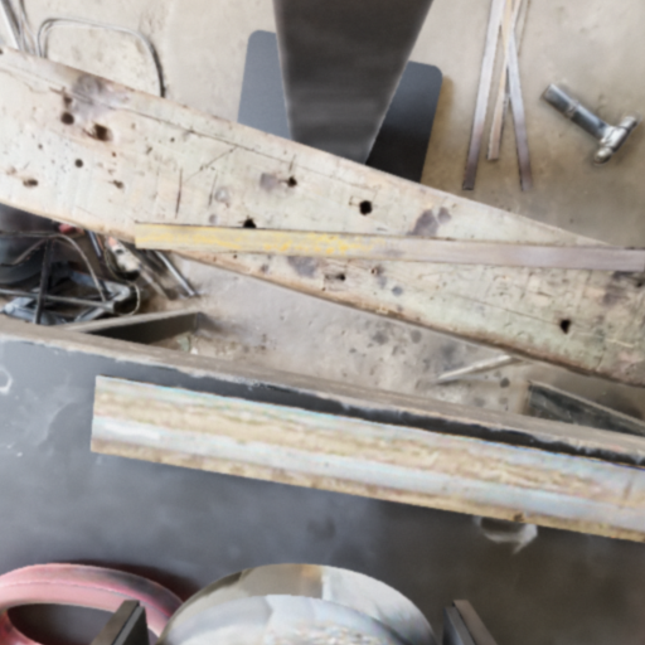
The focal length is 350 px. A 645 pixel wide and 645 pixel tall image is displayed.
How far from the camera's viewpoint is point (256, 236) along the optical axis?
16.97 inches

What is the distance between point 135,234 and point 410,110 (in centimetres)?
78.9

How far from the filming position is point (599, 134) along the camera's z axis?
0.96m

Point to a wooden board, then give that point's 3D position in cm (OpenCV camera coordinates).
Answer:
[124, 155], at (-23.4, -19.4, 41.9)

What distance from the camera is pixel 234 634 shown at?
74mm

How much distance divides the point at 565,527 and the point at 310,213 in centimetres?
38.4

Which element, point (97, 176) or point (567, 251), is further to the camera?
point (567, 251)

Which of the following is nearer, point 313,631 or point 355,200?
point 313,631

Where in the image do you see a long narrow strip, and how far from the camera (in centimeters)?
(423, 470), 13.3 centimeters

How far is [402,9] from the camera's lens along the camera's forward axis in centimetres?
35.9

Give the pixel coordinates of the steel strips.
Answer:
[522,126]

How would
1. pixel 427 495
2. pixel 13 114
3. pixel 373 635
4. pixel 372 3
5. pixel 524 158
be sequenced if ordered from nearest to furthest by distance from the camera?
1. pixel 373 635
2. pixel 427 495
3. pixel 372 3
4. pixel 13 114
5. pixel 524 158

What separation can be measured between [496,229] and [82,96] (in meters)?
0.51

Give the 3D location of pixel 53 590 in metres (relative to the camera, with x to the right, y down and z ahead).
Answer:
(-0.103, 0.102, 0.120)

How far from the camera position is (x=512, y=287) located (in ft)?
1.50

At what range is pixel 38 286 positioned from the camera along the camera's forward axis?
0.92 metres

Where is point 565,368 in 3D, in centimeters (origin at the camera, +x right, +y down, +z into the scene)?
(32.4, 6.4, 47.5)

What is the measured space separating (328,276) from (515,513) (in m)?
0.34

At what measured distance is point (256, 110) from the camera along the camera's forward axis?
2.988 ft

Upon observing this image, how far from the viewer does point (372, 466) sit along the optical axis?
132 mm

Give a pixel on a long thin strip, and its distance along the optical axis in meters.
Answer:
(287, 245), 0.434 meters
